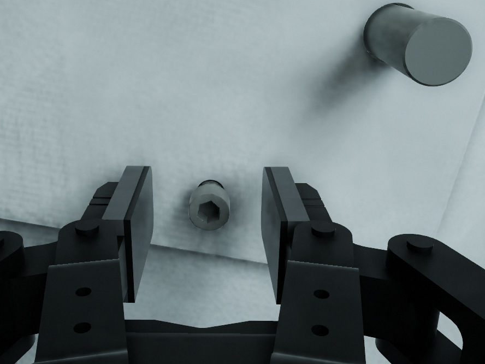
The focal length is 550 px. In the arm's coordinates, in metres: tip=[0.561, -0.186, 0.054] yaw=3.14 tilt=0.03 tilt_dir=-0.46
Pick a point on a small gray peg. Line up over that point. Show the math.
Small gray peg: at (216, 211)
Where the gripper would land: (207, 197)
Offset right in the picture ≈ 0.003 m
Offset up in the picture ≈ -0.007 m
Picture right, in the arm's axes = (cos(yaw), sin(yaw)) = (cos(3.14), sin(3.14)) = (-1.000, 0.002)
Picture up, in the arm's axes = (-sin(yaw), cos(yaw)) = (-0.002, -1.000)
Move = offset right × picture right + offset up × picture up = 0.003 × (-1.000, 0.002) + (-0.007) × (-0.002, -1.000) = (-0.003, 0.007) m
New position = tip + move = (0.561, -0.186) + (-0.003, 0.007) = (0.558, -0.179) m
Distance to move = √((-0.003)² + 0.007²) = 0.008 m
Lined up before the move (within 0.02 m)? 0.008 < 0.02, so yes
